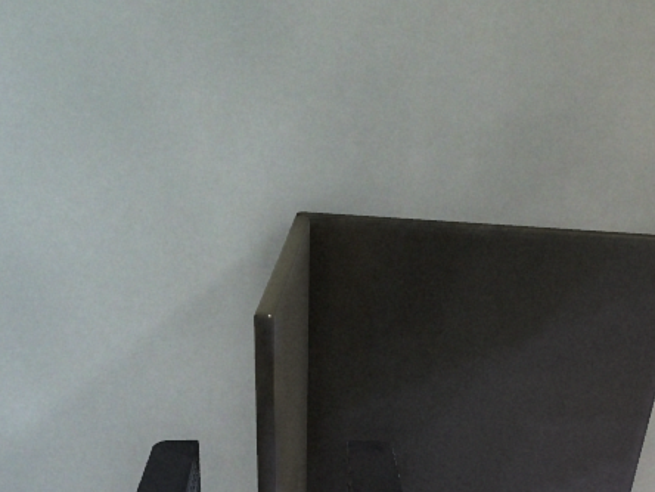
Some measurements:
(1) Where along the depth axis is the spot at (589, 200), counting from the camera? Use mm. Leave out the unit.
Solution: 131
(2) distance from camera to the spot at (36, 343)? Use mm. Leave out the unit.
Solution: 158
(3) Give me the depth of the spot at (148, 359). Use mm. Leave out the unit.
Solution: 156
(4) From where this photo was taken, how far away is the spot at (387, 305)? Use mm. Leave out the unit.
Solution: 143
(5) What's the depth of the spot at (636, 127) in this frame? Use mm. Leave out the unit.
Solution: 125
